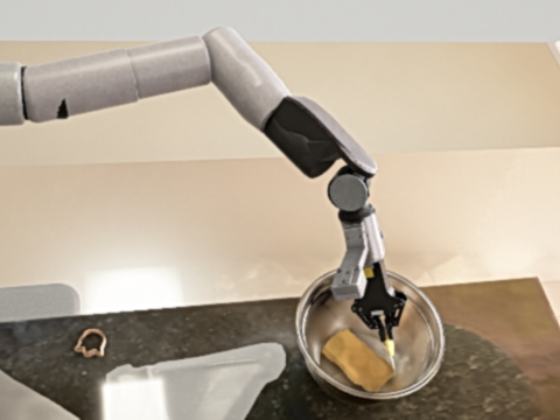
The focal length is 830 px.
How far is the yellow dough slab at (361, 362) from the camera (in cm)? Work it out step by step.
True size ≈ 12.4 cm
Edge pixels: (332, 336), (383, 383)
Apparent size = √((383 − 332)² + (383 − 336)²) = 69 px
Depth = focal length × true size / apparent size = 830 × 12.4 / 69 = 149.2 cm
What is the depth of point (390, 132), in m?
3.18
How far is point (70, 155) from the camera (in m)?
2.82
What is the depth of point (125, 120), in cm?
297.5
